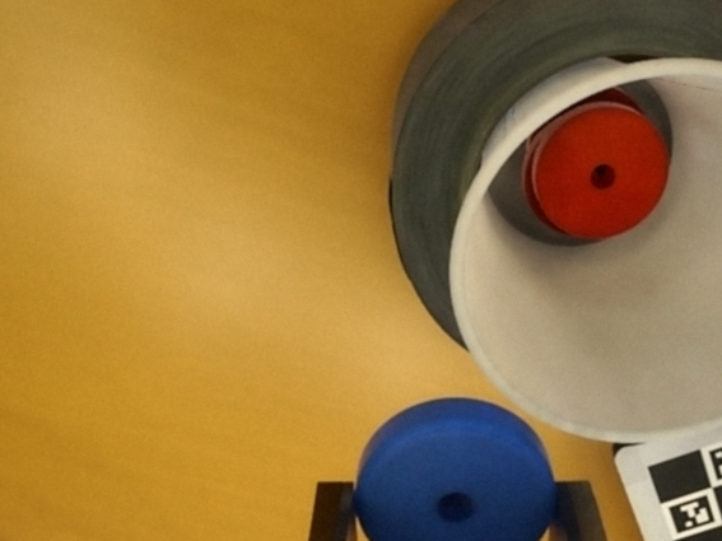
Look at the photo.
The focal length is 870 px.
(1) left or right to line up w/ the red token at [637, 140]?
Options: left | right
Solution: right
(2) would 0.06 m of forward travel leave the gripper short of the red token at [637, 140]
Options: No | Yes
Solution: Yes
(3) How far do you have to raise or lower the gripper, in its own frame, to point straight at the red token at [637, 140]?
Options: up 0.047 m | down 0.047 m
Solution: up 0.047 m
